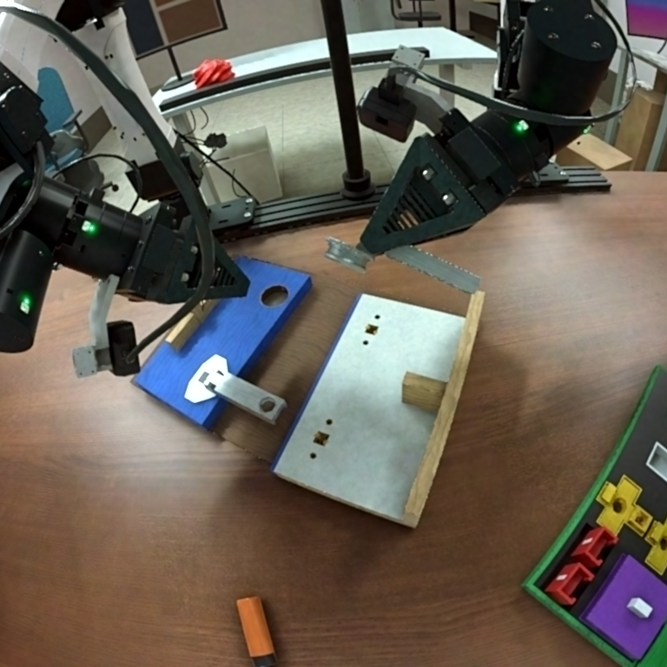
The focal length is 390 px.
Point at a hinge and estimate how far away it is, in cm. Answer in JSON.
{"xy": [424, 264], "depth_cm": 25.8}
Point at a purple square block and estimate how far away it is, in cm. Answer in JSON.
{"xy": [638, 596], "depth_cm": 18.9}
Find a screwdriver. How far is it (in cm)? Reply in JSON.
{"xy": [254, 614], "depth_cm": 25.0}
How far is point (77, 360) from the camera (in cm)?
23.1
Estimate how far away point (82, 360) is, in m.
0.234
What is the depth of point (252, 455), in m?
0.355
